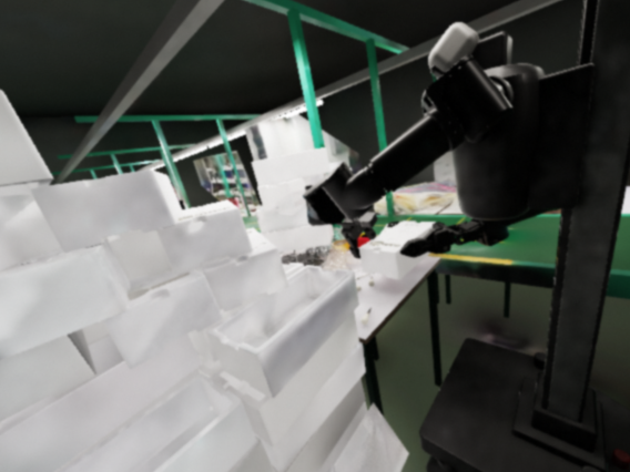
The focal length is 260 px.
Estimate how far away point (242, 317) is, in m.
0.587
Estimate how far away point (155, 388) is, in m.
0.520
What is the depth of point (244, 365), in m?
0.480
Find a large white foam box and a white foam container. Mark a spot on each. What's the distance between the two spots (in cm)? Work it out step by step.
Large white foam box: at (310, 164), depth ≈ 112.5 cm
White foam container: at (274, 324), depth ≈ 66.0 cm
Difference in the image plane ≈ 56.8 cm
Depth difference = 112.5 - 66.0 = 46.5 cm
Total distance = √(difference in the image plane² + depth difference²) = √(56.8² + 46.5²) = 73.4 cm
